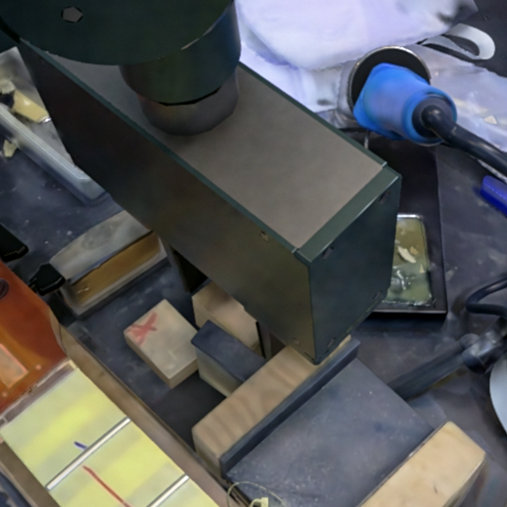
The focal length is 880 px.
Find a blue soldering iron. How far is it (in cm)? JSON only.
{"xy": [394, 93], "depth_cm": 32.0}
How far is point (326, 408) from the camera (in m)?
0.398
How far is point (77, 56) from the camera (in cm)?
16.4
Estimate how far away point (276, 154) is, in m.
0.285
